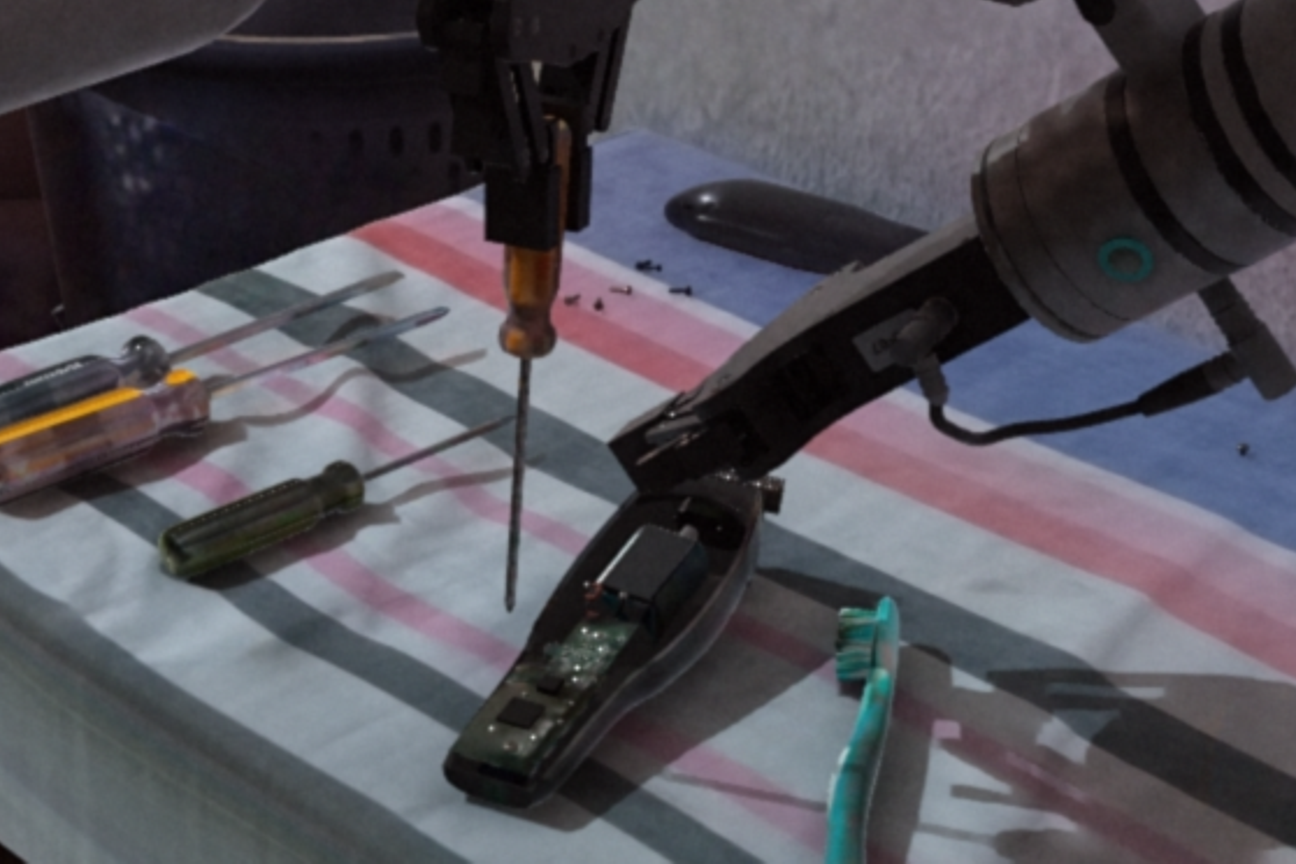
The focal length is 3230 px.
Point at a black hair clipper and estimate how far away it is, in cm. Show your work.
Pixel: (618, 591)
Edges: (553, 589), (680, 674)
Size in pixels = √((680 − 553)² + (674 − 589)²) = 153 px
Real size ≈ 4.4 cm
Distance from the camera = focal length × real size ÷ size in pixels = 3230 × 4.4 ÷ 153 = 92.9 cm
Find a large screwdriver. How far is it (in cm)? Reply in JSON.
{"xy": [82, 440], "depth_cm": 99.8}
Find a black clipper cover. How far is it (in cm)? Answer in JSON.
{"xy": [756, 210], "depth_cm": 115.5}
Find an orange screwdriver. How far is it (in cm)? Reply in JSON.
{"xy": [523, 268], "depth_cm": 81.4}
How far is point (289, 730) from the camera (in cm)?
87.5
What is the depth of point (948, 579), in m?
0.941
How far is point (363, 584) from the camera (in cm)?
94.9
